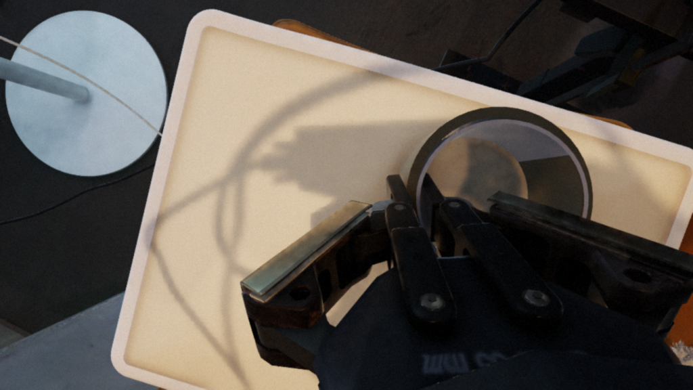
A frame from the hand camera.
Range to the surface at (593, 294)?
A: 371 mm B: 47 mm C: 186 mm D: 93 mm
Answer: D
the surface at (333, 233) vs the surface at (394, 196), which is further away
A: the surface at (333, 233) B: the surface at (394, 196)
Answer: B
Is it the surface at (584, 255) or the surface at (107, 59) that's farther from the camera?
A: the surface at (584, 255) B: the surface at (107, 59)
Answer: B
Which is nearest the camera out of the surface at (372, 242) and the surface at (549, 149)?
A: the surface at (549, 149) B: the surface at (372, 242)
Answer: B
